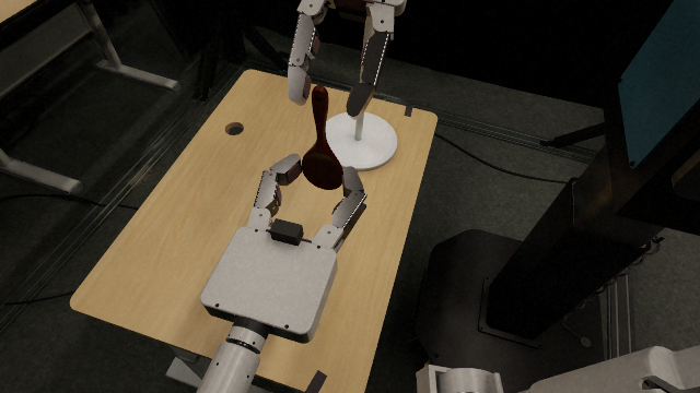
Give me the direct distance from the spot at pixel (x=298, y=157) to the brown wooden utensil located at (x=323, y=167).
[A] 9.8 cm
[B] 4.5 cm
B
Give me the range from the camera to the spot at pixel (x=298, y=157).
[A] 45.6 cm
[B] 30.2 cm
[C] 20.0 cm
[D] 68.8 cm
D
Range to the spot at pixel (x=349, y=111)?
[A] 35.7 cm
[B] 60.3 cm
B
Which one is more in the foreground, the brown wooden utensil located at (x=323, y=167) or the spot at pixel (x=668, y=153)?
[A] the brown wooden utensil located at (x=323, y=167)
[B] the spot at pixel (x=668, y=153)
B
